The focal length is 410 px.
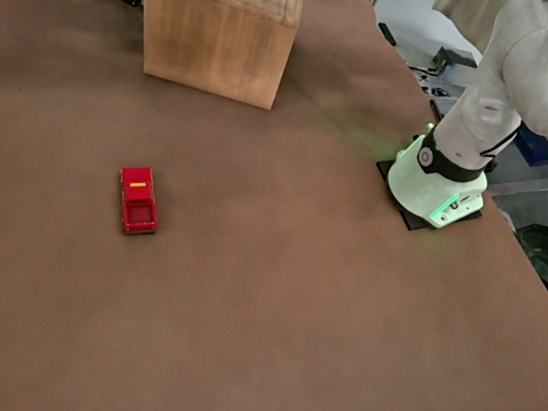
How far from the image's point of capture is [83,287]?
590 millimetres

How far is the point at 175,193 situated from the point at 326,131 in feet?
1.17

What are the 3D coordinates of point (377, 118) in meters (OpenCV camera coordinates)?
(0.244, -0.205, 0.949)

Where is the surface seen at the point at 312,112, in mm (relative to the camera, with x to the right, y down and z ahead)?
(86, -204, 900)

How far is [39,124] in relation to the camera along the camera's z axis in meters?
0.71

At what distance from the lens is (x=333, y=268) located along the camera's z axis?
2.306 feet

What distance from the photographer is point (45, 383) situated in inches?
20.50

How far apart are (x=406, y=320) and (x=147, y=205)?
46.4 cm

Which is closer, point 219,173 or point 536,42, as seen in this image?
point 536,42

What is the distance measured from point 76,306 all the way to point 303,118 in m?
0.55

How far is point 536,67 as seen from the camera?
49.9 centimetres

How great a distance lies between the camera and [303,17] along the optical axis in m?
1.09

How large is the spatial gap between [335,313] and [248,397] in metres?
0.18

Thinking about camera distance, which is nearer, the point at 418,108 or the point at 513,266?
the point at 513,266

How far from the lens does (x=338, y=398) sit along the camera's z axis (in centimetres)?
59.0

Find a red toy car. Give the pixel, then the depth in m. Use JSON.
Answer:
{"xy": [137, 221], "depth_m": 0.642}

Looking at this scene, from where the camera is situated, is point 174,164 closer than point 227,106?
Yes

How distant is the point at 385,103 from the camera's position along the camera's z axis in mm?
987
